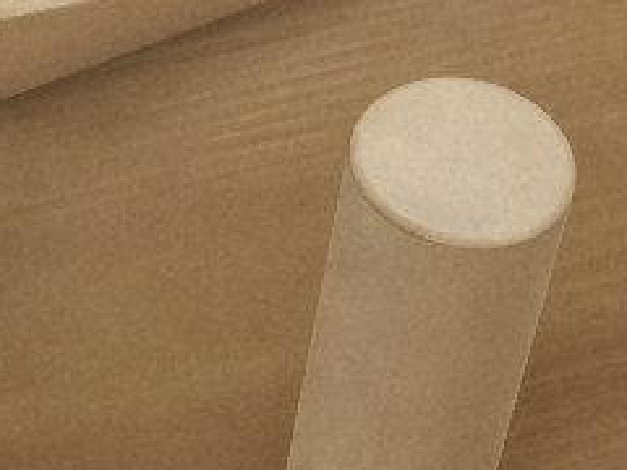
the surface at column 113, row 408 ↔ the tall plain wooden cylinder @ column 393, row 283 distance: 9.3 centimeters.
the tall plain wooden cylinder @ column 393, row 283 z-depth: 40.2 centimeters.
measured distance the surface at column 406, row 9 to the surface at column 9, row 105: 7.3 centimeters.
